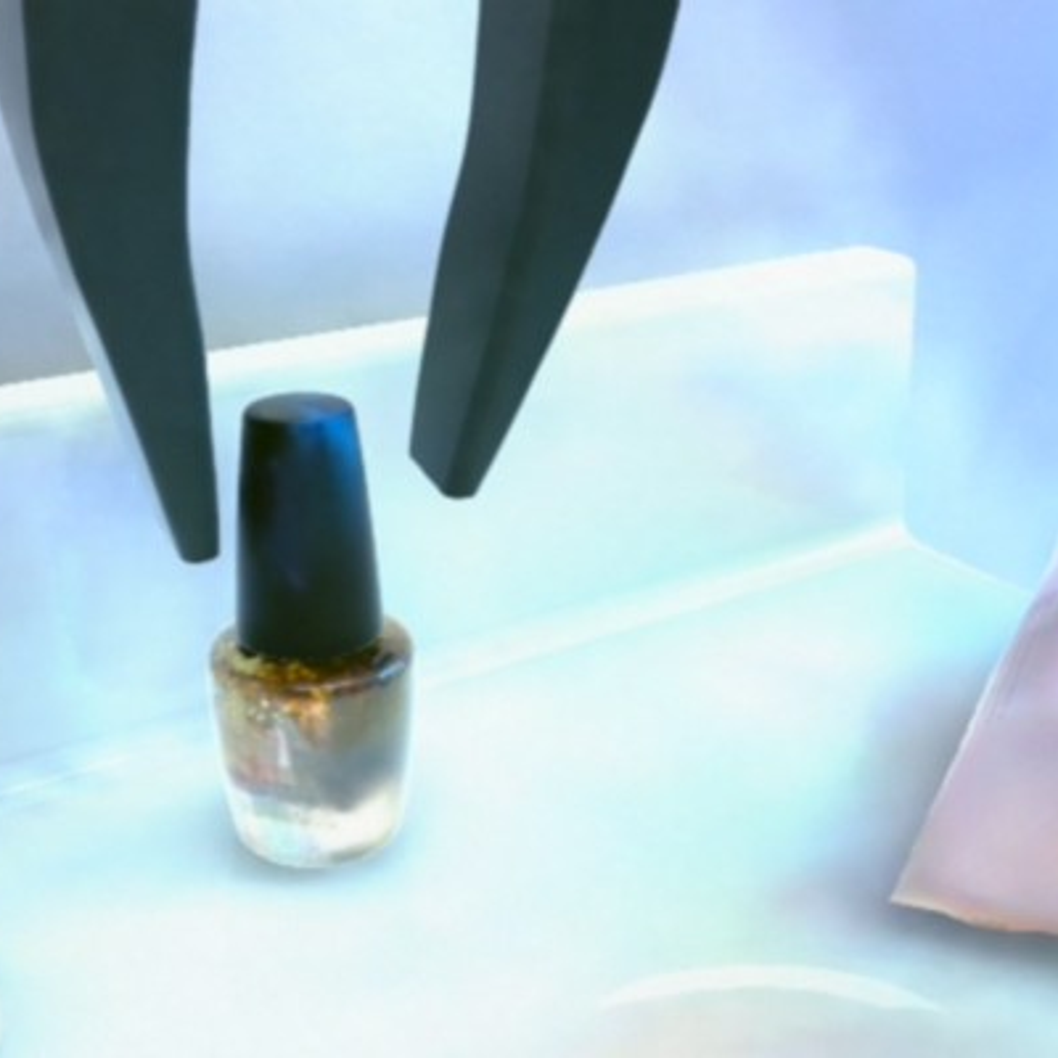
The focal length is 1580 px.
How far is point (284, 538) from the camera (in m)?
0.227
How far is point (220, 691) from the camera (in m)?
0.236
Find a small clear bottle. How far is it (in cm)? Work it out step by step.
Location: (353, 736)
Opposite edges: (217, 746), (414, 736)
Apparent size = sqrt((414 - 217)^2 + (746 - 736)^2) = 197 px
Real size: about 3.0 cm
Depth = focal length * real size / apparent size = 1580 * 3.0 / 197 = 24.1 cm
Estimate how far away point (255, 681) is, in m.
0.232
